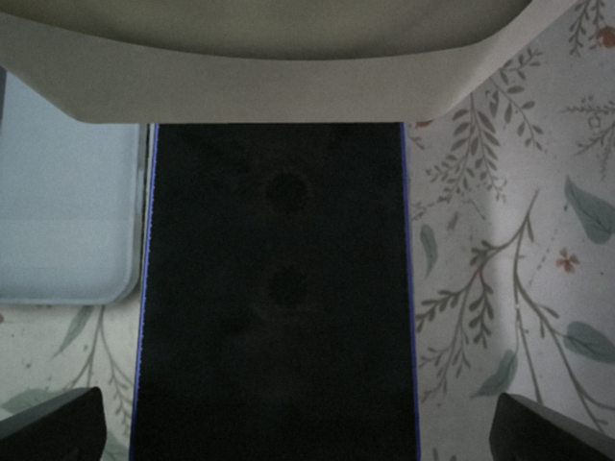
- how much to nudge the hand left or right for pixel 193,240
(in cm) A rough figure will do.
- left: 3 centimeters
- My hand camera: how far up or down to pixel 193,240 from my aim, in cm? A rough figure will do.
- up: 3 centimeters
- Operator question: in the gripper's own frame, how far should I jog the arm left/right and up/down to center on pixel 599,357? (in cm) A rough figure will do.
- right: 13 centimeters, down: 5 centimeters
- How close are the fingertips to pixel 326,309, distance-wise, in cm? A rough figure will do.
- ~3 centimeters
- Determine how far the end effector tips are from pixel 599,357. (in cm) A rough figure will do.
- ~17 centimeters
